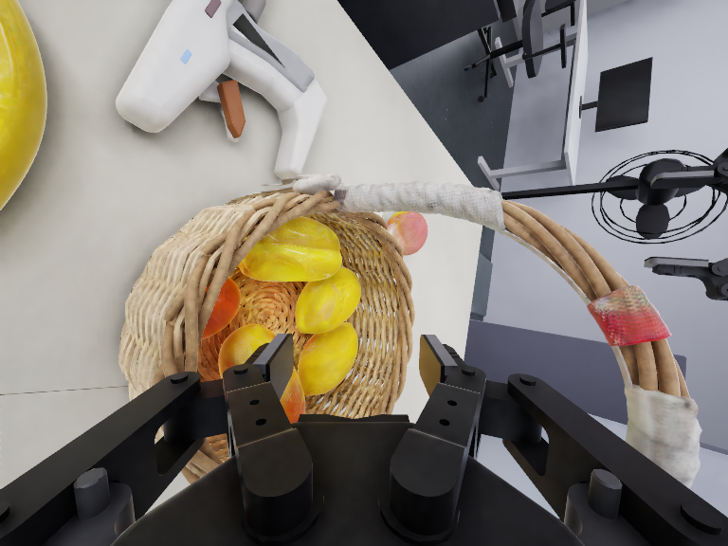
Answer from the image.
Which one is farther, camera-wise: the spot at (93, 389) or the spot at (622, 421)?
The spot at (622, 421).
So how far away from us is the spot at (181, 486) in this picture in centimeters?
22.4 centimetres.
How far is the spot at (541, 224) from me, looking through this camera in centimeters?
11.8 centimetres.
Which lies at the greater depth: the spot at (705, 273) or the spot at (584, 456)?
The spot at (705, 273).
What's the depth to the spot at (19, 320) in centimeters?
15.6 centimetres.
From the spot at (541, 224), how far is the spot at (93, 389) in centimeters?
26.6 centimetres.
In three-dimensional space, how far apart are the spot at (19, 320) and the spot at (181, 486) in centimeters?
16.1 centimetres.
